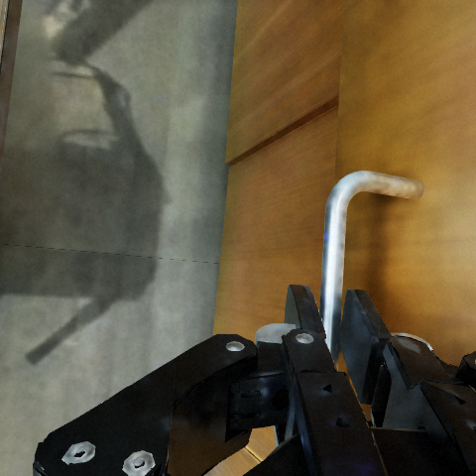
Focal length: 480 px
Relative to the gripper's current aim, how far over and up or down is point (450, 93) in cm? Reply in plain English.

4.5 cm to the right and 7.5 cm up, then it's aligned.

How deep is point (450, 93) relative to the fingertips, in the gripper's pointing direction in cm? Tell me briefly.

2.0 cm or so.

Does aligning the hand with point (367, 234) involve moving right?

Yes

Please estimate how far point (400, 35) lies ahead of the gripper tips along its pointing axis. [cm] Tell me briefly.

About 5.8 cm.

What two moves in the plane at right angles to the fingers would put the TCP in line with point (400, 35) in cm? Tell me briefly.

3.7 cm to the right and 9.8 cm up.

